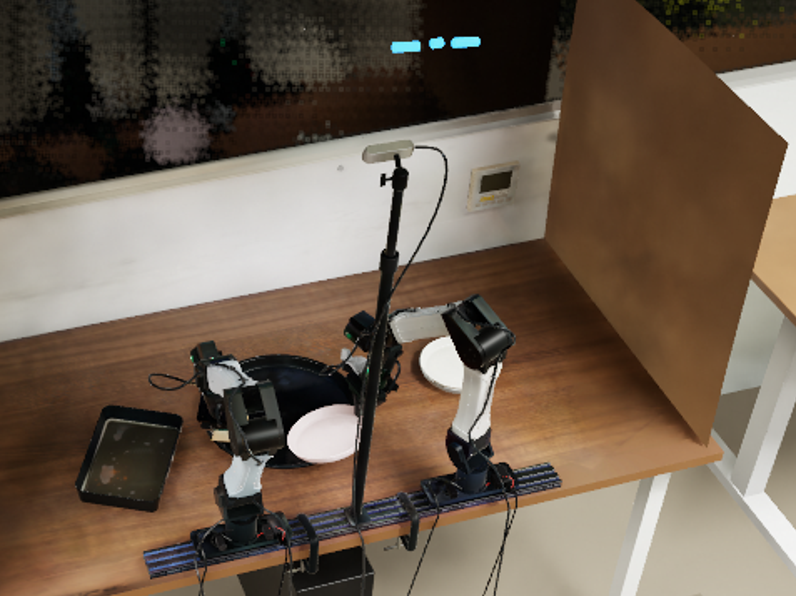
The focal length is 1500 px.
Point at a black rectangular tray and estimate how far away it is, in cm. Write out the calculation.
Pixel: (110, 461)
Endpoints: (88, 445), (169, 470)
Apparent span = √((169 - 88)² + (470 - 445)²) = 85 px
Real span ≈ 18.4 cm
Distance from the camera = focal length · real span / apparent span = 1500 · 18.4 / 85 = 324.7 cm
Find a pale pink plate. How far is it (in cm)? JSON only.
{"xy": [331, 424], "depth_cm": 328.0}
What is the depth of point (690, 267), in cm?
316.0
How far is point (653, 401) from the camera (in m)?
3.379
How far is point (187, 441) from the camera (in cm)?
329.9
